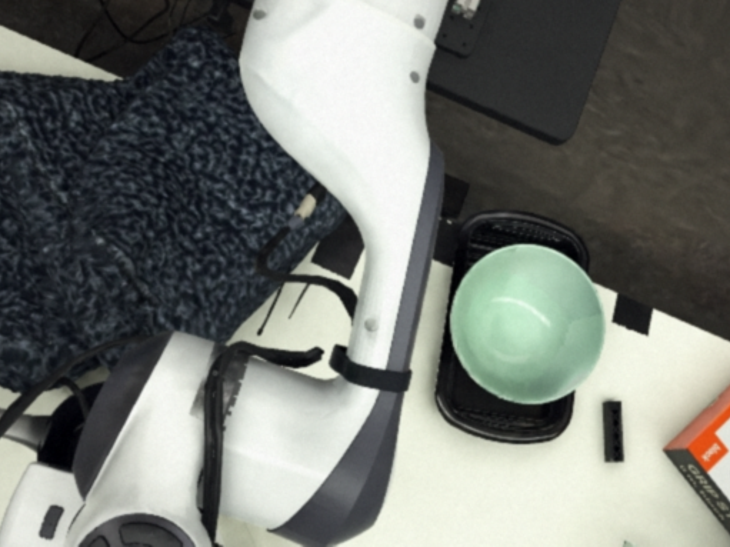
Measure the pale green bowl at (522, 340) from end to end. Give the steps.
Physical size: about 16.7 cm
Edge pixels: (471, 268), (584, 381)
Size in pixels = sqrt((584 - 471)^2 + (381 - 268)^2) = 160 px
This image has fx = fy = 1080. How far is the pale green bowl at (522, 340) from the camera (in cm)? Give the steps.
Distance from the camera = focal length * physical size / size in pixels = 1080 * 16.7 / 160 = 112.7 cm
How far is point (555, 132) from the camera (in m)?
1.284
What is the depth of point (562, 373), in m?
1.161
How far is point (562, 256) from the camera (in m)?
1.144
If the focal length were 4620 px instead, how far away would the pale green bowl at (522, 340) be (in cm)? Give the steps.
Distance from the camera = focal length * physical size / size in pixels = 4620 * 16.7 / 160 = 482.2 cm
